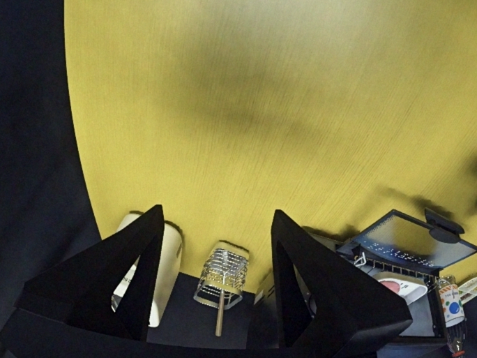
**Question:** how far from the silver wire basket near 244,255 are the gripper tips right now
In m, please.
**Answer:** roughly 0.374m

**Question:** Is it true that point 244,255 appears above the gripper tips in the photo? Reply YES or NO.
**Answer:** NO

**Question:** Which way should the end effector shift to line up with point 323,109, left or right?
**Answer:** right

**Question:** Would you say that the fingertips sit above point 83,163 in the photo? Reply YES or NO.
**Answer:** NO

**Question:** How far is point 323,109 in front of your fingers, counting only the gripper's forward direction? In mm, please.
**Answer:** roughly 191mm

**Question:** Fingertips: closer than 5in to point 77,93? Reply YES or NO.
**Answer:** NO

